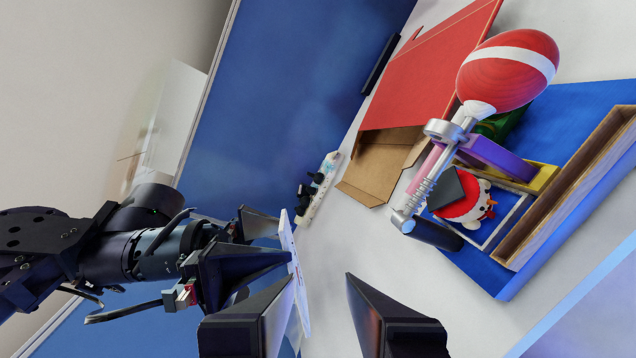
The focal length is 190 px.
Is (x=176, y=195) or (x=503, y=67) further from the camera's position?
(x=176, y=195)

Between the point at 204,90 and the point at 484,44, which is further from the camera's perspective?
the point at 204,90

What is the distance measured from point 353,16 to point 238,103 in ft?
1.346

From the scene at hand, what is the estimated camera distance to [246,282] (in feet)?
0.586

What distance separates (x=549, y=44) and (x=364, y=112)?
48.4 centimetres

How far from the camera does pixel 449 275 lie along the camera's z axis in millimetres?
229

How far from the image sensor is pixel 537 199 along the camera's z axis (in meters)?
0.156

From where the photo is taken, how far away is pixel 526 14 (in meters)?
0.265

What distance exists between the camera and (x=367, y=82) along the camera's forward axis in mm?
609

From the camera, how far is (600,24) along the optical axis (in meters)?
0.194

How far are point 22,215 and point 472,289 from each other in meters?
0.436

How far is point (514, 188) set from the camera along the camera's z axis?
17.8 centimetres

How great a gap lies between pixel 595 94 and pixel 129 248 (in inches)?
17.42

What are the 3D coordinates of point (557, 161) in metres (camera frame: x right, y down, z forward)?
(0.206, -0.015, 0.166)

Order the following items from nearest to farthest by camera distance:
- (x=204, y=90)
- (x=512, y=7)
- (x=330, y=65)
1. (x=512, y=7)
2. (x=204, y=90)
3. (x=330, y=65)

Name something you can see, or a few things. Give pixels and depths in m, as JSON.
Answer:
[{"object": "red box", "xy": [432, 93], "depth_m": 0.272}, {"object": "long black bar", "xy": [396, 38], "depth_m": 0.568}, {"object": "socket strip", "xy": [328, 171], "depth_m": 0.602}, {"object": "snowman doll", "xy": [475, 196], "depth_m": 0.172}, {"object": "black power adapter", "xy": [306, 190], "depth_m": 0.614}, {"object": "purple block", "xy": [507, 162], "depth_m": 0.156}]

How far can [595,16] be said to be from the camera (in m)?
0.200

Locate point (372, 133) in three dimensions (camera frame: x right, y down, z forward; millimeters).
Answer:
(142, -120, 505)
